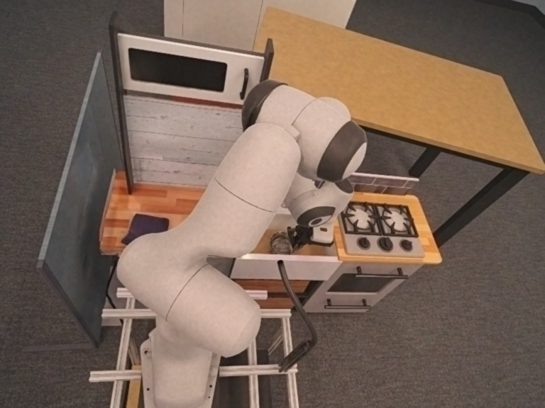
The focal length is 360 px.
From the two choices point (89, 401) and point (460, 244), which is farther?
point (460, 244)

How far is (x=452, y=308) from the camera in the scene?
1754mm

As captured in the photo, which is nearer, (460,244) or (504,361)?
(504,361)

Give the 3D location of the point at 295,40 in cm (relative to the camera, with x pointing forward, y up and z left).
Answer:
(150.3, 68.7, -9.6)

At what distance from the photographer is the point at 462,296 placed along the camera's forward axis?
181.0cm

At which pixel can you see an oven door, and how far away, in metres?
(367, 287), 1.390 metres

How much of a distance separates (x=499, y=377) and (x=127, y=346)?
62.92 inches

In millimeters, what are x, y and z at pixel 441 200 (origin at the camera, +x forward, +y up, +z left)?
(2195, 20, -1034)

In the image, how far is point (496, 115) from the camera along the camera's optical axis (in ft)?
4.977

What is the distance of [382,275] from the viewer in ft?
3.952

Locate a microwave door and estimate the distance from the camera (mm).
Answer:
(213,81), 870 mm

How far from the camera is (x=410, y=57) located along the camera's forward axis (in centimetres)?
164.7

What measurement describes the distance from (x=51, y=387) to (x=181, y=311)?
1.015 metres

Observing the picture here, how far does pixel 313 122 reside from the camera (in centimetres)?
53.9

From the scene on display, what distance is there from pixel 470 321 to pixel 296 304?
4.762ft

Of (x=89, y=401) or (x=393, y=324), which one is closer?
(x=89, y=401)

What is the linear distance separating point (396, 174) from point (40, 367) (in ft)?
6.585

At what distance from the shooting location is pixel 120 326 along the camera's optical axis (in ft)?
4.477

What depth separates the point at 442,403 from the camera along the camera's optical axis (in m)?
1.472
